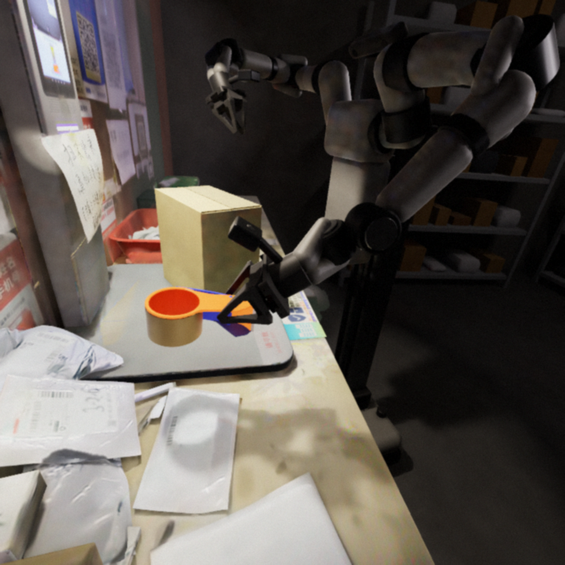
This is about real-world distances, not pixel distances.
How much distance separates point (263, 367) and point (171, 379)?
6.87 inches

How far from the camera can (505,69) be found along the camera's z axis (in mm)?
370

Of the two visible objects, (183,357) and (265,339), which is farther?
(265,339)

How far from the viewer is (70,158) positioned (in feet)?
1.845

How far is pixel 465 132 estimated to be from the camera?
380mm

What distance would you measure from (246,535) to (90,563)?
0.586ft

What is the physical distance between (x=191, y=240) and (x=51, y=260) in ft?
0.874

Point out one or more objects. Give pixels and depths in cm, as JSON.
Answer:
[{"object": "white mailer", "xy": [195, 485], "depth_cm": 42.2}, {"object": "grey kiosk machine", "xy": [42, 162], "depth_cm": 52.4}]

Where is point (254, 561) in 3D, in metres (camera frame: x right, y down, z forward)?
(-0.032, 0.317, 0.352)

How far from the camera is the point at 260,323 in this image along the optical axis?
1.463ft

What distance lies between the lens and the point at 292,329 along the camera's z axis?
2.541 ft

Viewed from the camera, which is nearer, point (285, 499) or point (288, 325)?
point (285, 499)

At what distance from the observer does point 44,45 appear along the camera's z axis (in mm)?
503

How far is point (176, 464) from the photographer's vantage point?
0.439m

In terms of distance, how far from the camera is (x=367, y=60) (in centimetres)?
73.0

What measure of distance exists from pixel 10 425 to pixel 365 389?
111.2 cm

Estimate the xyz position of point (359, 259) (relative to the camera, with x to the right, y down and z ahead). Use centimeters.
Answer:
(22.0, -6.6, 88.5)

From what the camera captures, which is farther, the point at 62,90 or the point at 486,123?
the point at 62,90
